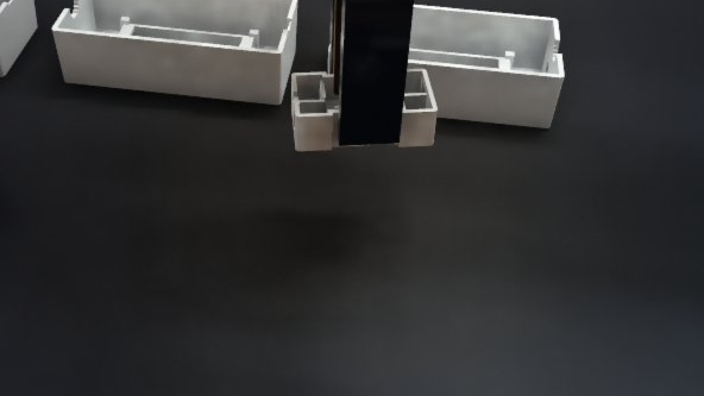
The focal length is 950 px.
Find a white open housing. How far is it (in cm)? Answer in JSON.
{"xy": [125, 27], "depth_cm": 34.4}
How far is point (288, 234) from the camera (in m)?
0.281
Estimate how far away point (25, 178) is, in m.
0.294
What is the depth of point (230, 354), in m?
0.247
